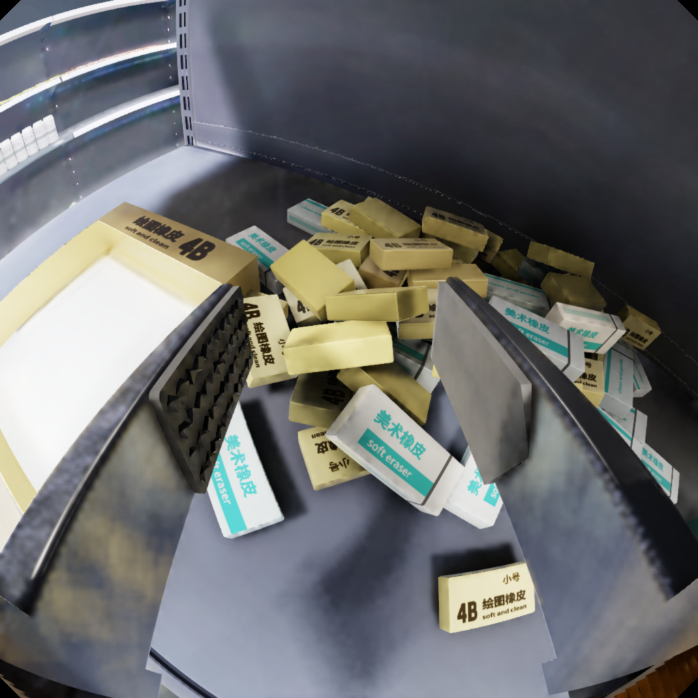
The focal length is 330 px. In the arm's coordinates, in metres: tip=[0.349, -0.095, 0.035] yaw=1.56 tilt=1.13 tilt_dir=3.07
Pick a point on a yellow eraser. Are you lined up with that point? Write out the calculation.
Yellow eraser: pixel (313, 345)
Spot straight below the gripper: (333, 367)
Error right in the picture ≈ -0.007 m
Error up in the picture ≈ 0.004 m
Picture right, in the arm's axes = (cos(yaw), sin(yaw)) = (cos(1.56), sin(1.56)) = (0.011, 1.000)
Picture up, in the arm's axes = (-sin(yaw), cos(yaw)) = (-1.000, 0.011)
Move = error right · picture right + error up · picture up = -0.007 · (0.011, 1.000) + 0.004 · (-1.000, 0.011) = (-0.004, -0.007) m
Goal = tip + move = (0.349, -0.095) + (-0.004, -0.007) = (0.345, -0.102) m
Distance to move = √((-0.004)² + (-0.007)²) = 0.008 m
Lined up (within 0.02 m)? 0.008 < 0.02, so yes
